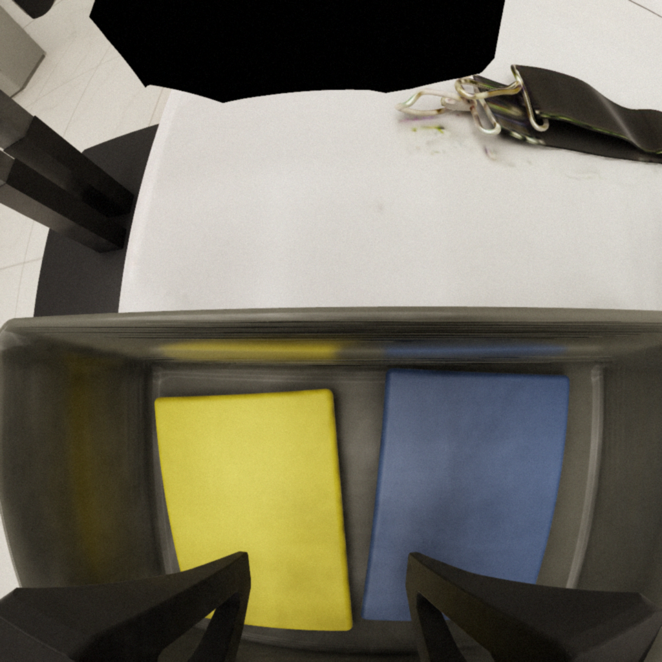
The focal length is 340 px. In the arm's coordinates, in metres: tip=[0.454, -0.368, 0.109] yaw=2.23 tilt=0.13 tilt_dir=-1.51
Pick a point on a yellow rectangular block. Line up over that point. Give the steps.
Yellow rectangular block: pixel (278, 515)
Going straight down, the gripper lands at: (333, 551)
Gap right in the picture ≈ -0.019 m
Gap up in the picture ≈ 0.013 m
Picture right, in the arm's axes = (cos(yaw), sin(yaw)) = (cos(2.23), sin(2.23)) = (-0.612, 0.790)
Picture up, in the arm's axes = (-sin(yaw), cos(yaw)) = (-0.790, -0.612)
Move = gap right × picture right + gap up × picture up = -0.019 × (-0.612, 0.790) + 0.013 × (-0.790, -0.612) = (0.001, -0.023) m
Goal = tip + move = (0.454, -0.368) + (0.001, -0.023) = (0.455, -0.391) m
Distance to move = √(0.001² + (-0.023)²) = 0.023 m
Already lined up (within 0.02 m)? 0.023 ≥ 0.02, so no
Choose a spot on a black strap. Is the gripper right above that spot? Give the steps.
Black strap: pixel (595, 117)
Going straight down, the gripper lands at: (333, 551)
Gap right in the picture ≈ 0.130 m
Gap up in the picture ≈ 0.181 m
Picture right, in the arm's axes = (cos(yaw), sin(yaw)) = (cos(2.23), sin(2.23)) = (-0.612, 0.790)
Picture up, in the arm's axes = (-sin(yaw), cos(yaw)) = (-0.790, -0.612)
Move = gap right × picture right + gap up × picture up = 0.130 × (-0.612, 0.790) + 0.181 × (-0.790, -0.612) = (-0.223, -0.008) m
Goal = tip + move = (0.454, -0.368) + (-0.223, -0.008) = (0.231, -0.376) m
Distance to move = √((-0.223)² + (-0.008)²) = 0.223 m
Lined up (within 0.02 m)? 0.223 ≥ 0.02, so no
